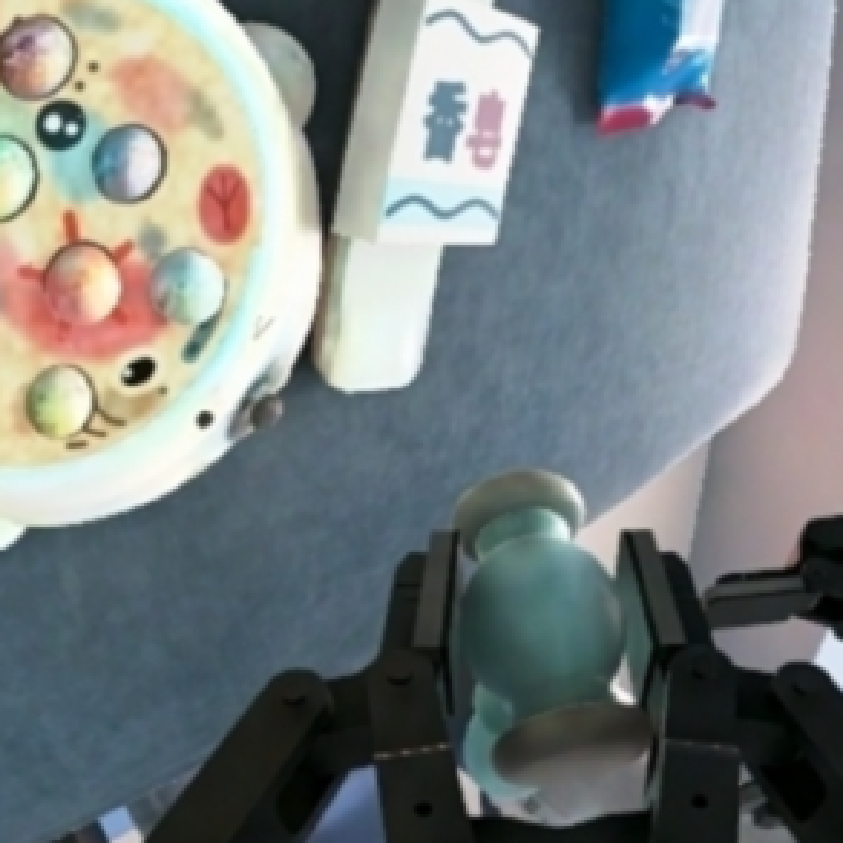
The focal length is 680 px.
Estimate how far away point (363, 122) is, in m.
0.236
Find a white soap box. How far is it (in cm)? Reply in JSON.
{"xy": [404, 171], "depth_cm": 23.3}
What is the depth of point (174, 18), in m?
0.160
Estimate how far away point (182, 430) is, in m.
0.213
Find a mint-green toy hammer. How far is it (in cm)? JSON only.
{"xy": [525, 740], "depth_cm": 11.3}
